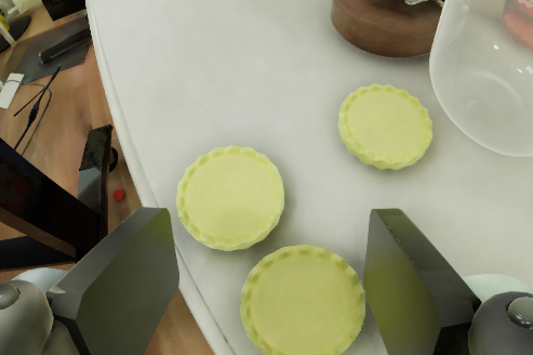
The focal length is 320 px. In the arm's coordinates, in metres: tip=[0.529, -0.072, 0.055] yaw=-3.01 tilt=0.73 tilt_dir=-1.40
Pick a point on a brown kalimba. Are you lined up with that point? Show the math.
Brown kalimba: at (359, 2)
Spot straight below the gripper: (273, 253)
Error right in the picture ≈ 0.032 m
Error up in the picture ≈ 0.094 m
Picture right, in the arm's axes = (cos(yaw), sin(yaw)) = (cos(-3.01), sin(-3.01)) = (-0.991, -0.131)
Picture up, in the arm's axes = (-sin(yaw), cos(yaw)) = (0.131, -0.991)
Move = error right · picture right + error up · picture up = 0.032 · (-0.991, -0.131) + 0.094 · (0.131, -0.991) = (-0.019, -0.097) m
New position = tip + move = (0.529, -0.072) + (-0.019, -0.097) = (0.510, -0.169) m
Distance to move = √((-0.019)² + (-0.097)²) = 0.099 m
Lined up (within 0.02 m)? 0.099 ≥ 0.02, so no
